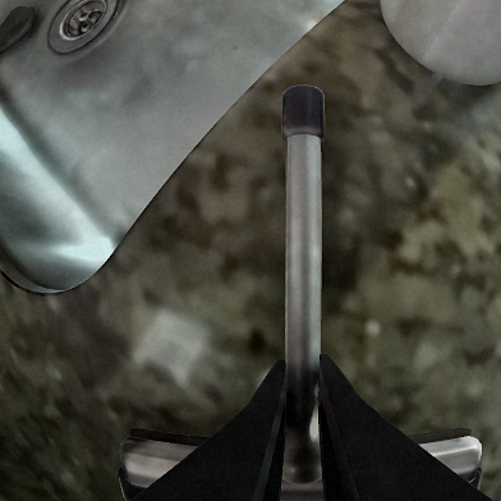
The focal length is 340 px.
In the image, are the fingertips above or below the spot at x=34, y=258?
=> below
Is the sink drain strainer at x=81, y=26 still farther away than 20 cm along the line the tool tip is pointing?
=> yes
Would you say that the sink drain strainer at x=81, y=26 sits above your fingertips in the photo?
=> yes
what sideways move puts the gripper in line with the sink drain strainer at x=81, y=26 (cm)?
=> left 24.6
